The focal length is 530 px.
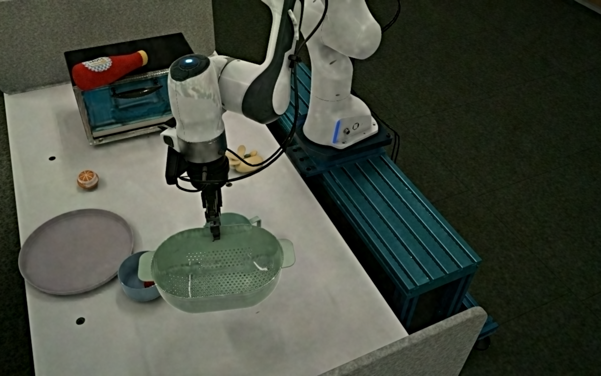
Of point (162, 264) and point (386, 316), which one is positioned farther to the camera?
point (386, 316)

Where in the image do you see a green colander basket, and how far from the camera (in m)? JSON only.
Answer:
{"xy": [148, 271], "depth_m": 1.034}

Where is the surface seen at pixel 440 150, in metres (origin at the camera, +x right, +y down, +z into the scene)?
(0.693, -0.184, 2.601)

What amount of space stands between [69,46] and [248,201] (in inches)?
34.44

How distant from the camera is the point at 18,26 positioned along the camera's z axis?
1.668 metres

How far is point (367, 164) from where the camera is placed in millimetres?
1608

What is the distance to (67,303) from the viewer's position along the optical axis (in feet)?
3.968

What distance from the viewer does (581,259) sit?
2.127m

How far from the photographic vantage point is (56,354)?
1118 mm

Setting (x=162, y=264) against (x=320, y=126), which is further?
(x=320, y=126)

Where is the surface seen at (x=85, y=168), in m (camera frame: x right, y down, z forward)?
(-0.630, -0.056, 1.543)

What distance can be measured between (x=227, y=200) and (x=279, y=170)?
7.69 inches

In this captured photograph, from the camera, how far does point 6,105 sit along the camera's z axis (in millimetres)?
1755

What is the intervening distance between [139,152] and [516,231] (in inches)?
61.43

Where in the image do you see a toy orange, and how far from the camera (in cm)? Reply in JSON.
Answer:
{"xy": [85, 179], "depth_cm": 146.0}

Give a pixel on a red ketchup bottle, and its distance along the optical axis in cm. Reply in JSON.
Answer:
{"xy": [95, 72], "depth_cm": 143.1}

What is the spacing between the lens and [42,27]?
1702 millimetres

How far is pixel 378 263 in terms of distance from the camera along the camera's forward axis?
1395 millimetres

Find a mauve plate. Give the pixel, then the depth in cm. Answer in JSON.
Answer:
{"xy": [87, 254], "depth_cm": 130.8}

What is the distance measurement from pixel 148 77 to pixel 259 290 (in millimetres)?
832

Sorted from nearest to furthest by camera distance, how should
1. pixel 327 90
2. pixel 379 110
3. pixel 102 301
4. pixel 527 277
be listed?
pixel 102 301 → pixel 327 90 → pixel 527 277 → pixel 379 110
